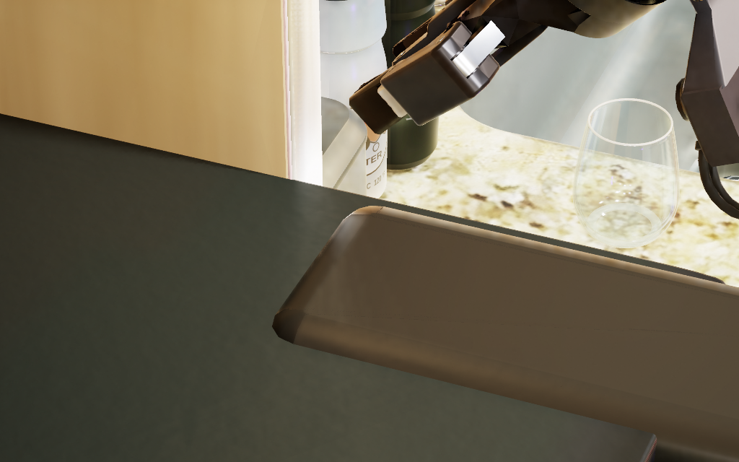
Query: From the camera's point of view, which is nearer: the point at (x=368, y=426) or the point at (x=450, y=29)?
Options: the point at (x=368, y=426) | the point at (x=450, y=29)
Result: the point at (x=368, y=426)
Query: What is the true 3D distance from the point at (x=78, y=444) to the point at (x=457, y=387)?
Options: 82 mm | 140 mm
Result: 82 mm
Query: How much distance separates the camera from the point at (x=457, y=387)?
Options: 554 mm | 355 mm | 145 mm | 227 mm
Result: 554 mm
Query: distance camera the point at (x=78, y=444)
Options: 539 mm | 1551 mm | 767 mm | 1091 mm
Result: 539 mm
